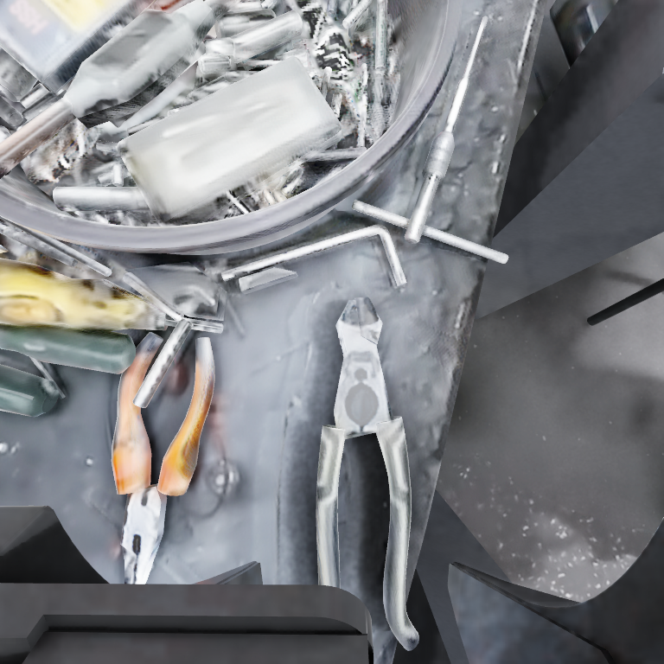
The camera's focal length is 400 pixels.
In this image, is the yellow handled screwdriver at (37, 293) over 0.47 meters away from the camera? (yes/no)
no
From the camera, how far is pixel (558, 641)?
0.071 meters
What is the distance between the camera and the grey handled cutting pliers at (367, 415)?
0.218 meters
